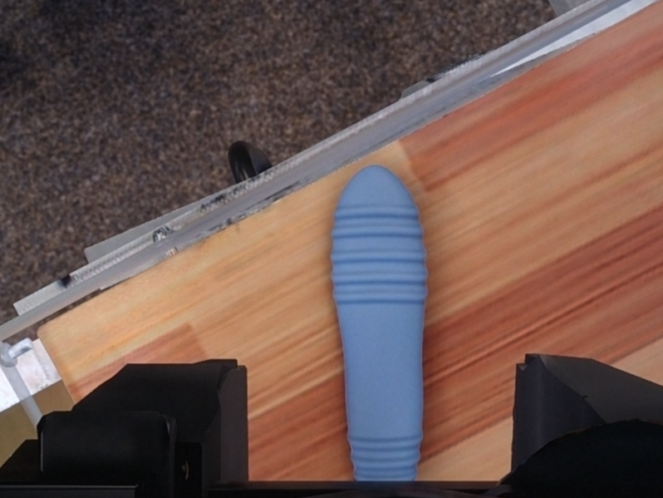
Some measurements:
nearest to cam (point 47,263|the blue handled metal spoon @ 373,374): the blue handled metal spoon @ 373,374
point 544,485 distance from lens: 94 millimetres
point 544,254 depth from viewpoint: 243 millimetres
